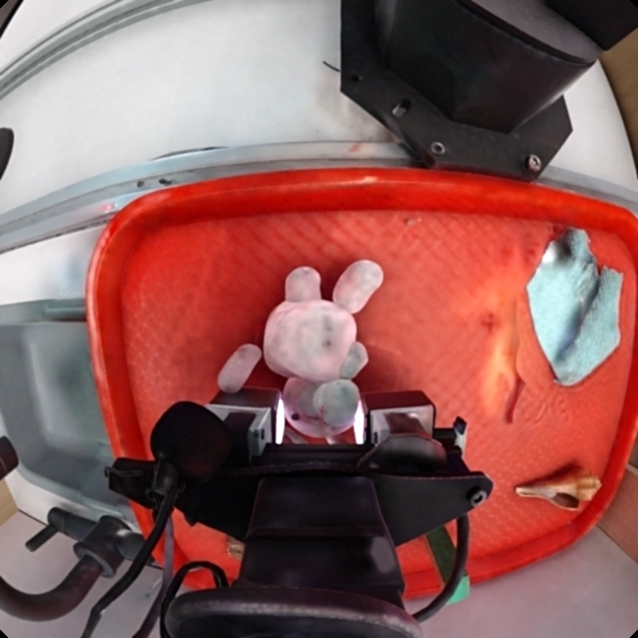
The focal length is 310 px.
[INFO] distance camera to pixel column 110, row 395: 14.9 centimeters
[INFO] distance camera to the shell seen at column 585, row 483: 14.5 centimeters
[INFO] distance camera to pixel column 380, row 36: 11.5 centimeters
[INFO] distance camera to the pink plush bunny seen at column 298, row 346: 11.4 centimeters
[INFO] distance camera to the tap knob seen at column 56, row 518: 16.2 centimeters
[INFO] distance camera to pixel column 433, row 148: 12.4 centimeters
